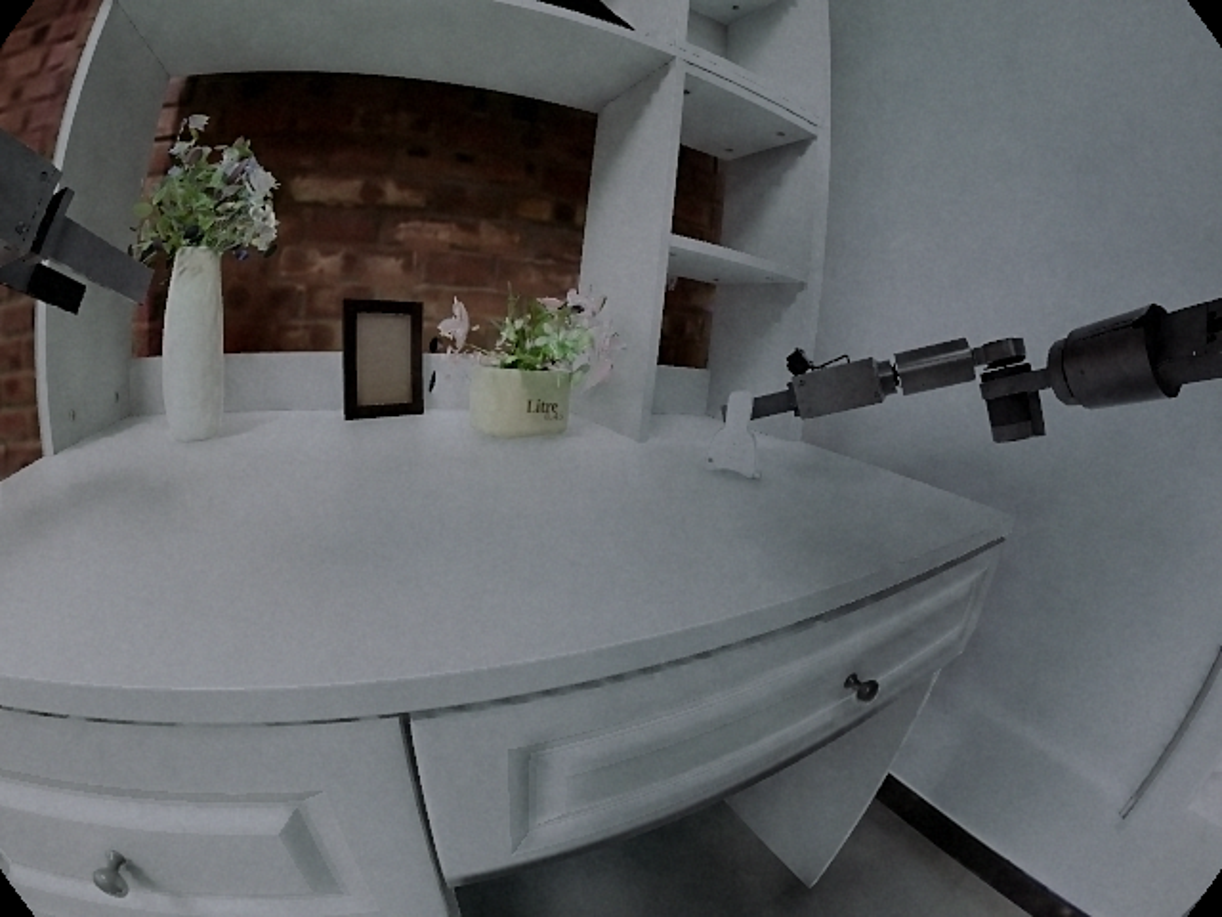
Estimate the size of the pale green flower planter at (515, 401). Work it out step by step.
True size ≈ 11.9 cm
Endpoints: (469, 400), (570, 404)
Apparent size = √((570 - 469)² + (404 - 400)²) = 101 px
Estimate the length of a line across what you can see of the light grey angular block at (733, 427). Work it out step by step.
True size ≈ 7.8 cm
Endpoints: (733, 392), (733, 469)
Apparent size = 469 - 392 = 77 px
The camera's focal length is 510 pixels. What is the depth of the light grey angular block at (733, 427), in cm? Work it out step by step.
Depth = focal length × true size / apparent size = 510 × 7.8 / 77 = 51.7 cm
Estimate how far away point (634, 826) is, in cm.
26.1
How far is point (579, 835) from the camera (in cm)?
24.1
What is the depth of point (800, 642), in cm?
27.9
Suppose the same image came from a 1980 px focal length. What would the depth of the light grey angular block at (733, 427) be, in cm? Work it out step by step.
Depth = focal length × true size / apparent size = 1980 × 7.8 / 77 = 200.6 cm
